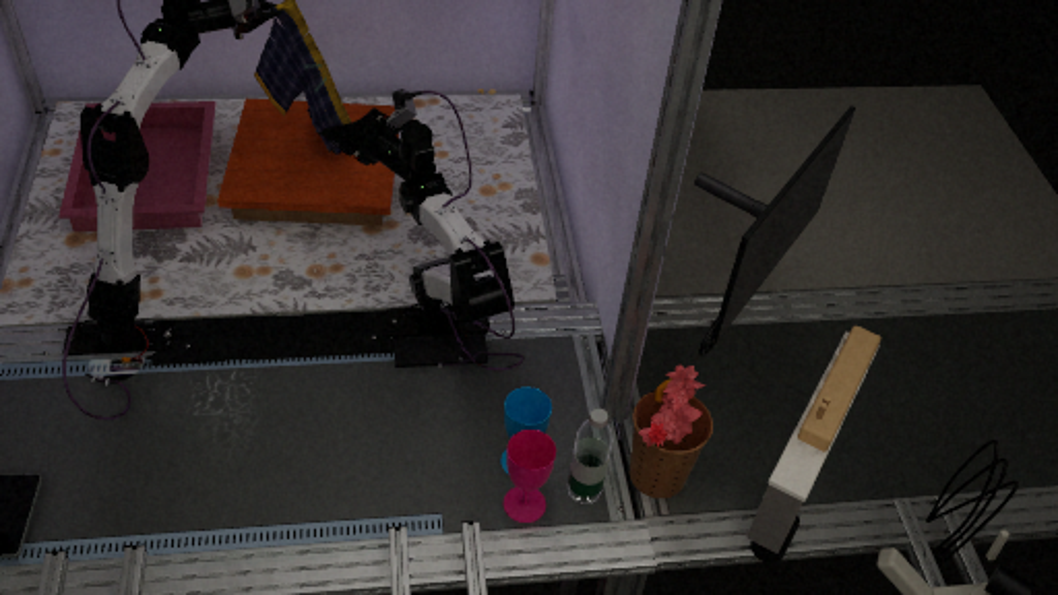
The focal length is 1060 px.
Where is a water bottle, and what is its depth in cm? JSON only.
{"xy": [585, 486], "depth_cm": 181.9}
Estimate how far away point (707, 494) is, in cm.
189.7
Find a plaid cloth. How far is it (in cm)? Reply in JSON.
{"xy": [288, 73], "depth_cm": 225.1}
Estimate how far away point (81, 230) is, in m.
2.227
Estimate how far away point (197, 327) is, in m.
2.079
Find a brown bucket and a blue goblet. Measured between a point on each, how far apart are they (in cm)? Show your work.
Brown bucket: at (676, 436), depth ~ 178.7 cm
Blue goblet: at (525, 403), depth ~ 185.2 cm
Gap in the image plane ~ 25.9 cm
Depth gap = 185.2 - 178.7 = 6.5 cm
Straight-line distance = sqrt(gap in the image plane**2 + depth gap**2) = sqrt(25.9**2 + 6.5**2) = 26.7 cm
